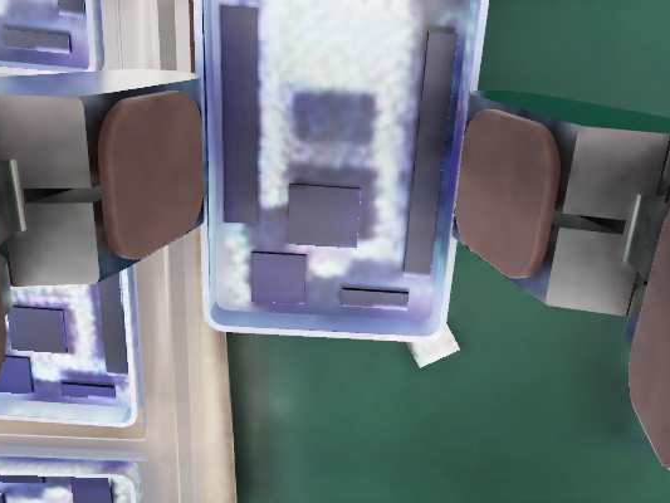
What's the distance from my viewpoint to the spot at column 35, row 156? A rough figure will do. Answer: approximately 0.10 m
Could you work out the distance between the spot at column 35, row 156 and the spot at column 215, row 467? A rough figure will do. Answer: approximately 0.17 m
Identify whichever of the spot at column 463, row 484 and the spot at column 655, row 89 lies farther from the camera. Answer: the spot at column 463, row 484
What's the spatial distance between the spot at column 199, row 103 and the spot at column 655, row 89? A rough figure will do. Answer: approximately 0.15 m
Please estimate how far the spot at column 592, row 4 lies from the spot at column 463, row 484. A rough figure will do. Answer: approximately 0.19 m
